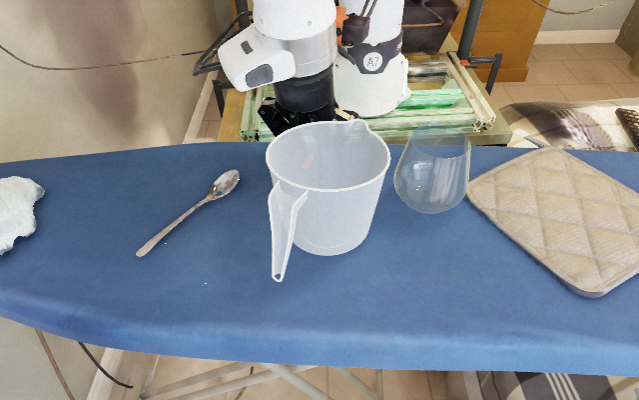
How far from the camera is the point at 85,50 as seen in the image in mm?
1167

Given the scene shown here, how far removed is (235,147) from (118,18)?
106.1cm

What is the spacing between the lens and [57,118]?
1.038 meters

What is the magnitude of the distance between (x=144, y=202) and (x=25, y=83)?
0.651 metres

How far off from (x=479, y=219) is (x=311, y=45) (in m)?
0.307

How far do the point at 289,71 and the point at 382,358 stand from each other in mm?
314

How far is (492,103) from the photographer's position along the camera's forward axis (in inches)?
34.49

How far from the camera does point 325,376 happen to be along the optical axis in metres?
1.261

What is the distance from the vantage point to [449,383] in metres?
1.191

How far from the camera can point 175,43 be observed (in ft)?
6.200

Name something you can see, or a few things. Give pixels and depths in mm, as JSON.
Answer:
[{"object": "translucent measuring cup", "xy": [338, 202], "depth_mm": 400}, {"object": "beige quilted pot holder", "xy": [545, 189], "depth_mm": 549}, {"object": "clear glass", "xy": [421, 185], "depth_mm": 474}, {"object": "silver spoon", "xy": [224, 181], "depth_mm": 568}]

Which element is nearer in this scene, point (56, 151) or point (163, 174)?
point (163, 174)

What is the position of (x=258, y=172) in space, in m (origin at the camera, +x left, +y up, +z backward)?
(0.092, 0.041, -0.590)

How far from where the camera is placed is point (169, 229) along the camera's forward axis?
0.501m

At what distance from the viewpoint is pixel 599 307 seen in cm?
42.5

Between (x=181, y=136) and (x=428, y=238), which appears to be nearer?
(x=428, y=238)

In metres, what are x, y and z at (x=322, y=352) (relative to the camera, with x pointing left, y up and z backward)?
(-0.004, -0.156, -0.407)

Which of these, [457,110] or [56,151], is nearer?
[457,110]
